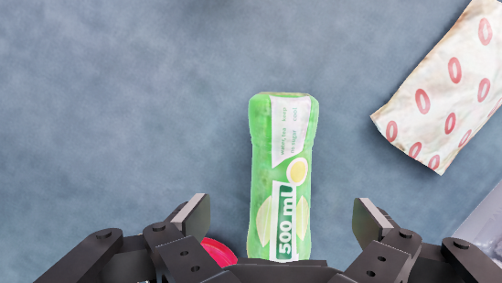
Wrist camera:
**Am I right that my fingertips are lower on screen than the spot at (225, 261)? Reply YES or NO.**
NO.

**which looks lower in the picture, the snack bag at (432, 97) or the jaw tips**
In the picture, the jaw tips appear lower than the snack bag at (432, 97).

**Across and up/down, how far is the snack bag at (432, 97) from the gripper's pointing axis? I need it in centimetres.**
The in-plane displacement from the gripper axis to the snack bag at (432, 97) amounts to 14 cm to the right and 7 cm up.

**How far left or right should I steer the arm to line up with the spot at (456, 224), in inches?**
Roughly 8 in to the right for the spot at (456, 224).

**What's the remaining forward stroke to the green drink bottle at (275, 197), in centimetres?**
Around 6 cm to go.

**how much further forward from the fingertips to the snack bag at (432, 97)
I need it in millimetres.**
Around 95 mm forward.

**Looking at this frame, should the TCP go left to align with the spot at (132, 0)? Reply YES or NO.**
YES

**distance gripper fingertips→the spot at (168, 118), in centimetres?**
17 cm in a straight line.

